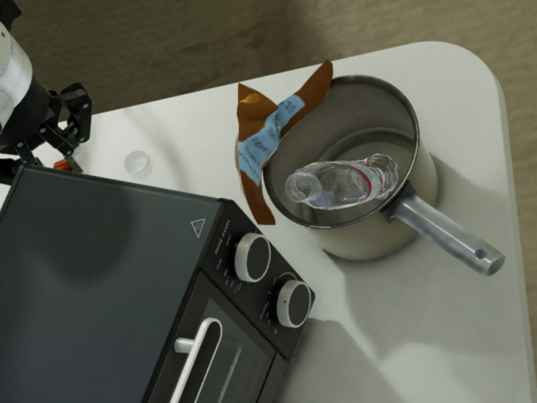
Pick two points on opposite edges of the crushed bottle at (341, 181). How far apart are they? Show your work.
Physical size ~ 4.4 cm
Edge pixels: (338, 160), (345, 207)
Apparent size = sqrt((345 - 338)**2 + (207 - 160)**2) = 48 px
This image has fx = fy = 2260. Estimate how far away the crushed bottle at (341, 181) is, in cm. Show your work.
Depth = focal length * physical size / apparent size = 2260 * 4.4 / 48 = 207.2 cm
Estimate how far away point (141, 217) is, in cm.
192.9
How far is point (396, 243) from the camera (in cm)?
205.0
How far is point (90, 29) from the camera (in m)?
3.280
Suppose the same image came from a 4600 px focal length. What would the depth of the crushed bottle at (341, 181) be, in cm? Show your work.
Depth = focal length * physical size / apparent size = 4600 * 4.4 / 48 = 421.7 cm
